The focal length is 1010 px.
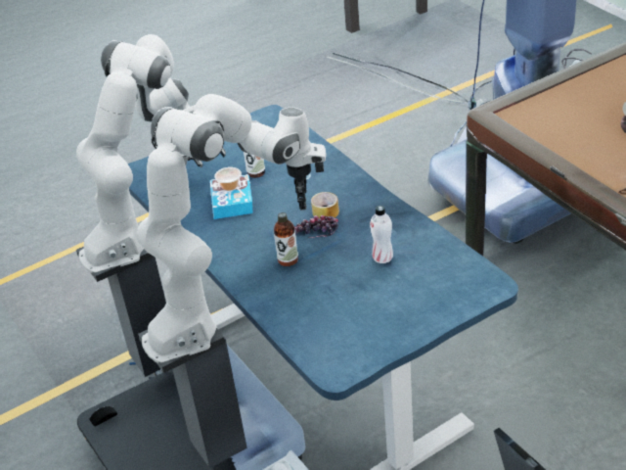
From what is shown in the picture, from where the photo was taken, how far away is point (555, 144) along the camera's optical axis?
11.970ft

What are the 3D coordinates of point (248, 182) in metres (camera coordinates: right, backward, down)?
(-0.224, -3.540, -0.183)

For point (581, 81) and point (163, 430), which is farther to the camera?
point (581, 81)

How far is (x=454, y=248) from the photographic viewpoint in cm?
324.7

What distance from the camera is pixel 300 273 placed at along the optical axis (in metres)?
3.216

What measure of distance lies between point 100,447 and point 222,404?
26.76 inches

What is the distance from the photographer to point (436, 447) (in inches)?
140.43

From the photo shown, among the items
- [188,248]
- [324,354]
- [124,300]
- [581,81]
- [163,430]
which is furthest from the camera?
[581,81]

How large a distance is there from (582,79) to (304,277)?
1.523m

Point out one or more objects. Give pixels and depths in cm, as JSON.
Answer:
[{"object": "orange jelly cup", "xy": [225, 174], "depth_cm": 349.3}, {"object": "brown container", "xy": [287, 238], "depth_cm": 317.3}, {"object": "yellow tape roll", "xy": [317, 207], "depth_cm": 339.0}]

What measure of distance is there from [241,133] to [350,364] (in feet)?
2.375

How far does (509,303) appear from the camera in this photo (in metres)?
3.064

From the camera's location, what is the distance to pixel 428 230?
3.328 metres

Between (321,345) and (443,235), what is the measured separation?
616 millimetres

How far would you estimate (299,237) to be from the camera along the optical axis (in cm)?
335.9

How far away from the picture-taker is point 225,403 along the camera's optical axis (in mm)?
3168

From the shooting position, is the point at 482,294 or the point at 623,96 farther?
the point at 623,96

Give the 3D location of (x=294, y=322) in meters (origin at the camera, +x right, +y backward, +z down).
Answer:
(-0.054, -3.044, 0.263)
